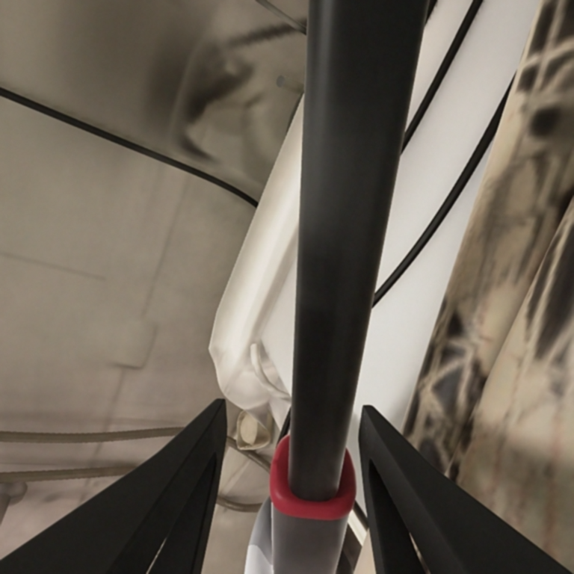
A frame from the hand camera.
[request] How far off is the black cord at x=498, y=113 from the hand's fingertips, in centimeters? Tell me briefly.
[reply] Looks like 16.9 cm.
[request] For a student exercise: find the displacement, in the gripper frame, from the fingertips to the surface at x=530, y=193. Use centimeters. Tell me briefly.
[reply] Should be 7.7 cm right, 6.3 cm up and 3.7 cm forward.
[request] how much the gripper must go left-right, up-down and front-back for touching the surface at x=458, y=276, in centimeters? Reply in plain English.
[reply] 6.0 cm right, 3.3 cm up and 3.8 cm forward from the fingertips.
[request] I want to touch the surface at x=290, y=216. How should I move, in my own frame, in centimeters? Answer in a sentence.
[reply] It needs 0.6 cm left, 1.7 cm up and 21.1 cm forward.
